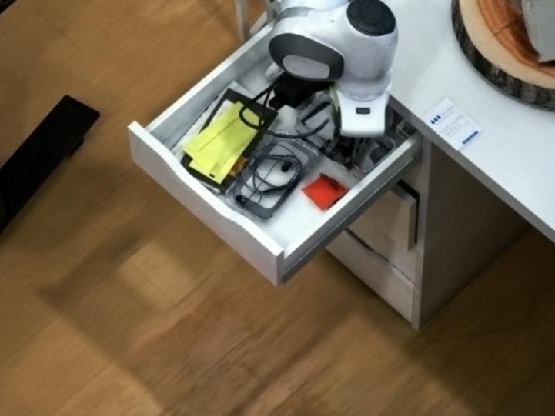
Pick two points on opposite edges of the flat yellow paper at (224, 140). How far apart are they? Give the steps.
Real size ≈ 6.0 cm
Edges: (210, 124), (234, 151)
Size in pixels = √((234 − 210)² + (151 − 124)²) = 36 px
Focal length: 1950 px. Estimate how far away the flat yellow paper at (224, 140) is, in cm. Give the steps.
Distance = focal length × real size / size in pixels = 1950 × 6.0 / 36 = 325.0 cm
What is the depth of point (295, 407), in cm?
350.0
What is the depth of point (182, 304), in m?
3.62
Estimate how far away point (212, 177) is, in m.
3.03
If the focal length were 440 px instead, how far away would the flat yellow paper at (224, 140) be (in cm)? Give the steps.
Distance = focal length × real size / size in pixels = 440 × 6.0 / 36 = 73.3 cm
